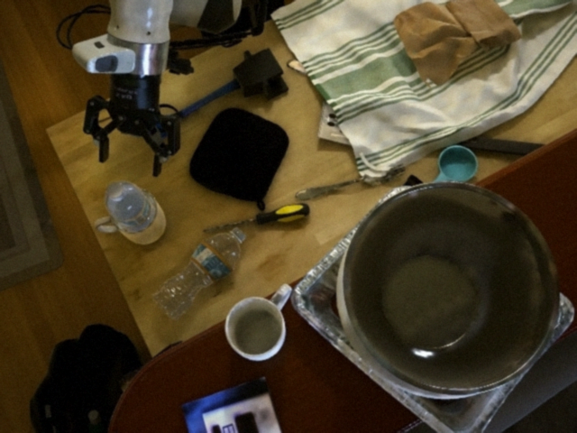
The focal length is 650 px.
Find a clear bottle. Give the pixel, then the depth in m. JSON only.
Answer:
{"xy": [220, 253], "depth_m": 1.145}

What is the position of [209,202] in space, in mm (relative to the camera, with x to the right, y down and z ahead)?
(-149, -26, 1222)

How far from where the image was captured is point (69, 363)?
5.967ft

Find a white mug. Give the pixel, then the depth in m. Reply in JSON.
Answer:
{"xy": [249, 330], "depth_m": 0.986}

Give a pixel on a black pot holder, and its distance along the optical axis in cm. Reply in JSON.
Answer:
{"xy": [238, 145], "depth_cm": 124.2}

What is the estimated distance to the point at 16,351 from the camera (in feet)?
6.789

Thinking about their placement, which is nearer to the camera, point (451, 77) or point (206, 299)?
point (206, 299)

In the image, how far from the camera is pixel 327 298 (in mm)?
998

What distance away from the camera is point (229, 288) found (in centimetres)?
117.4

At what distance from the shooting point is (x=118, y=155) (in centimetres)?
125.4

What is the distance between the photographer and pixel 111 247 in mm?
1202

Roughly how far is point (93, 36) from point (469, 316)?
1.950m

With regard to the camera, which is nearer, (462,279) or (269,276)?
(462,279)

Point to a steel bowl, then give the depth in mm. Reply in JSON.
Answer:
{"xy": [409, 280], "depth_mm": 912}

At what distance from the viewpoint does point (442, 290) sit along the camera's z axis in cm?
90.8

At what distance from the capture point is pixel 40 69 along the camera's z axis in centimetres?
235.5

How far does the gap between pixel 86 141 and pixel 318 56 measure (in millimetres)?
486

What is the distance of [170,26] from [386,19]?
0.474 m

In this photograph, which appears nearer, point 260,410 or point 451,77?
point 260,410

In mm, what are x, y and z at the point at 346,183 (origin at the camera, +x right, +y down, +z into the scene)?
(108, -61, 1208)

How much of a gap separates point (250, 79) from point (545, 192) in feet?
1.873

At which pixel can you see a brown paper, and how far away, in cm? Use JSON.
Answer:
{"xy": [439, 59], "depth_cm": 126.4}
